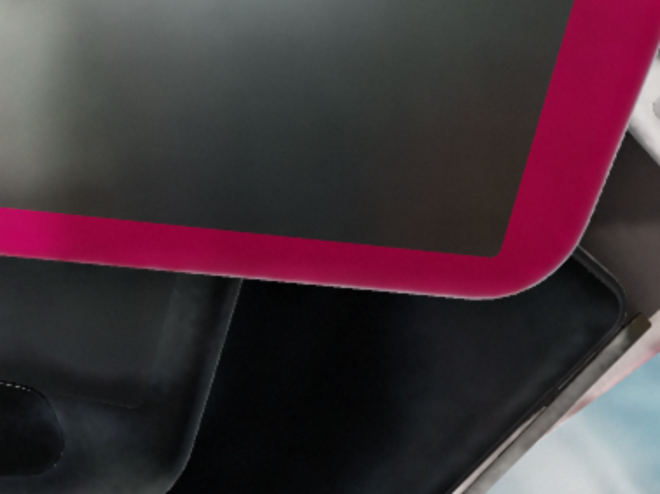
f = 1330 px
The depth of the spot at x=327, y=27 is 139 mm.
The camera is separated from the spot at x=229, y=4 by 138 mm.
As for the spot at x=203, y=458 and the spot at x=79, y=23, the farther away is the spot at x=203, y=458.
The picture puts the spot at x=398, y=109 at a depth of 142 mm.
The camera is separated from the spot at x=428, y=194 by 145 mm.
